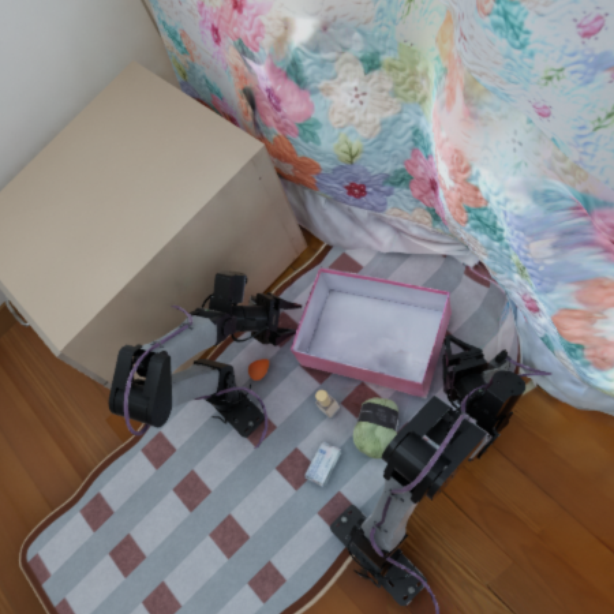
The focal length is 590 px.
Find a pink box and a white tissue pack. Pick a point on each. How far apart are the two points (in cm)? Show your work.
Pink box: at (358, 332), depth: about 134.3 cm
White tissue pack: at (325, 457), depth: about 125.1 cm
Offset in the image plane: about 28.5 cm
Depth offset = 134.3 - 125.1 = 9.2 cm
Distance = sqrt(offset in the image plane^2 + depth offset^2) = sqrt(28.5^2 + 9.2^2) = 29.9 cm
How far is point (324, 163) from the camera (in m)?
1.217
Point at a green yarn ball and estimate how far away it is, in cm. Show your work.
Pixel: (375, 442)
Edges: (367, 455), (385, 398)
Apparent size = sqrt((385 - 367)^2 + (455 - 398)^2) = 60 px
Physical size: about 12.3 cm
Depth = focal length * physical size / apparent size = 590 * 12.3 / 60 = 121.0 cm
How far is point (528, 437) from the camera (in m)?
1.168
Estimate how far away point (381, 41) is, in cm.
98.1
